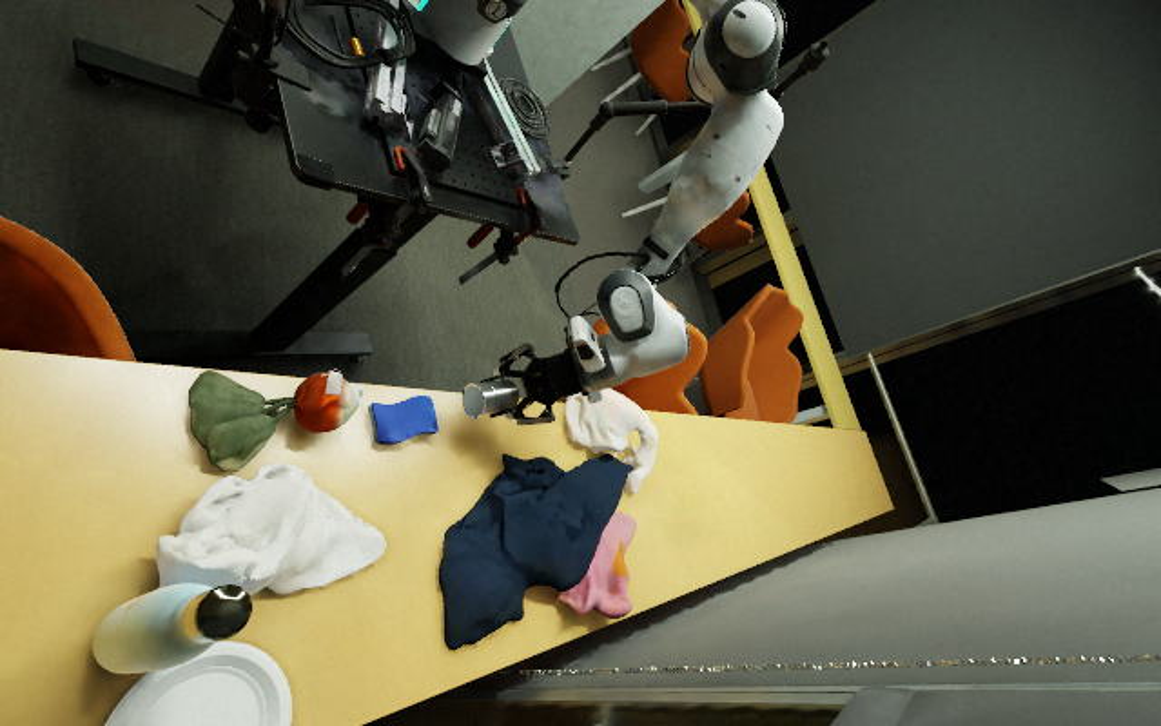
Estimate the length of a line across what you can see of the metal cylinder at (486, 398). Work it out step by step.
Real size: about 9.4 cm
Endpoints: (462, 402), (518, 395)
Size in pixels = sqrt((518 - 462)^2 + (402 - 395)^2) = 56 px
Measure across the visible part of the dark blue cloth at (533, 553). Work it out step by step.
Real size: about 23.7 cm
Endpoints: (471, 506), (576, 585)
Size in pixels = sqrt((576 - 471)^2 + (585 - 506)^2) = 131 px
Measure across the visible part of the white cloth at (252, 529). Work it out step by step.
Real size: about 22.5 cm
Endpoints: (177, 533), (369, 523)
Size in pixels = sqrt((369 - 177)^2 + (533 - 523)^2) = 192 px
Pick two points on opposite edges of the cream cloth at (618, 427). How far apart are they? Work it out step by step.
Real size: about 14.7 cm
Endpoints: (595, 453), (638, 405)
Size in pixels = sqrt((638 - 595)^2 + (453 - 405)^2) = 64 px
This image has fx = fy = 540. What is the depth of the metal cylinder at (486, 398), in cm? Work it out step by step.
Distance = focal length * real size / size in pixels = 540 * 9.4 / 56 = 90.6 cm
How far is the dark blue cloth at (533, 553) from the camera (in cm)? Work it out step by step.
Distance = focal length * real size / size in pixels = 540 * 23.7 / 131 = 97.7 cm
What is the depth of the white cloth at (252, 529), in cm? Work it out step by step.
Distance = focal length * real size / size in pixels = 540 * 22.5 / 192 = 63.3 cm
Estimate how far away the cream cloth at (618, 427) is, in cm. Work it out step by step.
Distance = focal length * real size / size in pixels = 540 * 14.7 / 64 = 124.0 cm
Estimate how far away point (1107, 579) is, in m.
0.82
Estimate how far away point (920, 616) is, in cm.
83.7
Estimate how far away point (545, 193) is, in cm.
113.1
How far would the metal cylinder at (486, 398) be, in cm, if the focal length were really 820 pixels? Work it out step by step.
Distance = focal length * real size / size in pixels = 820 * 9.4 / 56 = 137.6 cm
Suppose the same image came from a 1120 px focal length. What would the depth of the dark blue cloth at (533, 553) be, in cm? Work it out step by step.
Distance = focal length * real size / size in pixels = 1120 * 23.7 / 131 = 202.6 cm
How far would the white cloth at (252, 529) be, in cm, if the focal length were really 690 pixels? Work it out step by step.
Distance = focal length * real size / size in pixels = 690 * 22.5 / 192 = 80.9 cm
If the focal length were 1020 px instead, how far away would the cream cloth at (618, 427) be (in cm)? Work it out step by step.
Distance = focal length * real size / size in pixels = 1020 * 14.7 / 64 = 234.3 cm
